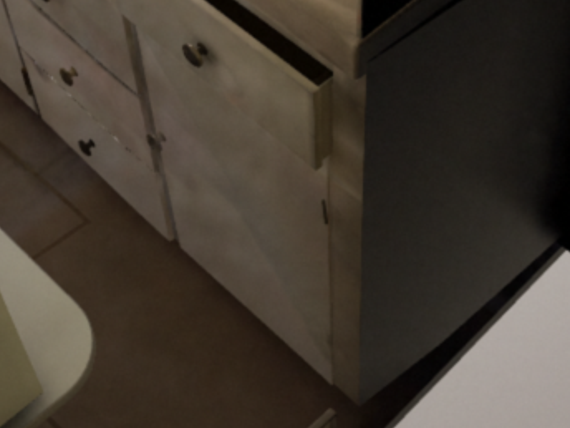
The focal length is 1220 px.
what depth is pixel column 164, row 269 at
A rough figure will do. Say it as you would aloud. Two hundred twenty-nine centimetres
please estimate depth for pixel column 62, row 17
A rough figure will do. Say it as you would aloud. One hundred ninety-five centimetres
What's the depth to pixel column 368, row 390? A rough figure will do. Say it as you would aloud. One hundred ninety-nine centimetres
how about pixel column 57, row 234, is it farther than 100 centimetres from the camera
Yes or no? Yes
